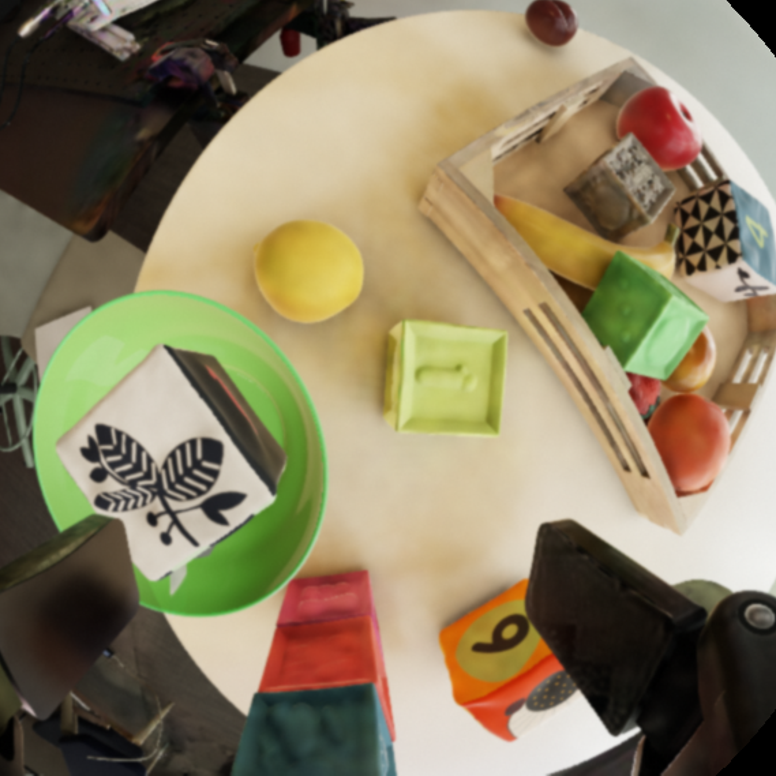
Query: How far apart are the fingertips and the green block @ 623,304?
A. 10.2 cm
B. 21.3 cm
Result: B
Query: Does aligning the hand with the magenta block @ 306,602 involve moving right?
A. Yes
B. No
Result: B
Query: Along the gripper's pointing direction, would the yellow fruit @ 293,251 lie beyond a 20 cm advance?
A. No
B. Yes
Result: A
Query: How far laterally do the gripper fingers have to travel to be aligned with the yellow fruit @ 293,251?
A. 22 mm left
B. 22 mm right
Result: A
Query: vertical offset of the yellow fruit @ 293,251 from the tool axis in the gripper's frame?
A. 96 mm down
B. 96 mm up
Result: B
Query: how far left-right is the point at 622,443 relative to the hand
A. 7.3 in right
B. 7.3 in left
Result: A
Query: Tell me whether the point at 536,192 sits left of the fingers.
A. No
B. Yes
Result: A
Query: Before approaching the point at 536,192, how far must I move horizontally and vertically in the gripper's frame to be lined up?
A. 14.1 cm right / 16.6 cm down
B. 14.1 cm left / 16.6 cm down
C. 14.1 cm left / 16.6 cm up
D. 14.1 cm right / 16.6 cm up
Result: D
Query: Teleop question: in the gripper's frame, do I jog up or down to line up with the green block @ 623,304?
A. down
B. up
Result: B
